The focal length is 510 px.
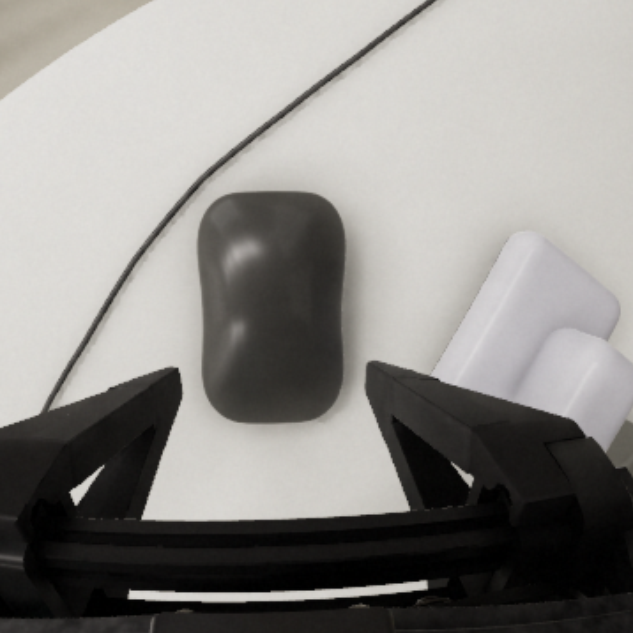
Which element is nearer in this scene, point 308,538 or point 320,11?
point 308,538

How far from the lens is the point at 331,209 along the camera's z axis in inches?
8.18

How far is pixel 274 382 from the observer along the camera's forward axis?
0.21m

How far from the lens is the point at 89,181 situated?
216mm

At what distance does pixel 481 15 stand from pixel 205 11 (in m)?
0.14

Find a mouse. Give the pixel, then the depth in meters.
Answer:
(292,269), 0.196 meters

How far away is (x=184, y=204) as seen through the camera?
0.731 ft

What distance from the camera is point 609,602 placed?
0.204 feet

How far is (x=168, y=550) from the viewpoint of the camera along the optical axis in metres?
0.08

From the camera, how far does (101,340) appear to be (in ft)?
0.75

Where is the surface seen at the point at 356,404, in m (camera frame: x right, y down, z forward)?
(0.020, 0.043, 0.246)

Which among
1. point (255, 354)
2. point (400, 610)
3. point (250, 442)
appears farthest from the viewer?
point (250, 442)

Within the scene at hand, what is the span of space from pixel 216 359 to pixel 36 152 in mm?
134

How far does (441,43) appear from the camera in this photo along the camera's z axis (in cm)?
22.3

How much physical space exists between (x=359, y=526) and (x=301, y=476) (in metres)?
0.17

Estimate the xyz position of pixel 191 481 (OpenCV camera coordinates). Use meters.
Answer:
(-0.063, 0.084, 0.244)

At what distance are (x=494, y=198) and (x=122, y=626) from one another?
0.780ft

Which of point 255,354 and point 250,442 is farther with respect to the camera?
point 250,442
